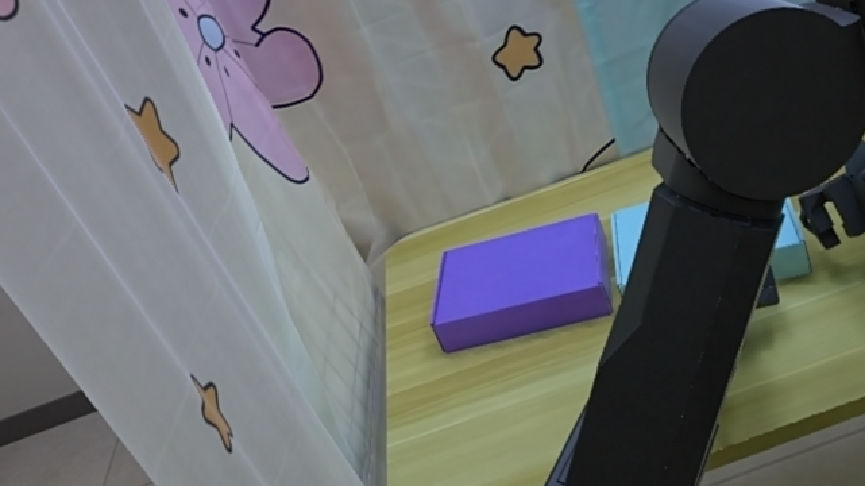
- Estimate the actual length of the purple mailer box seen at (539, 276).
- 0.234 metres
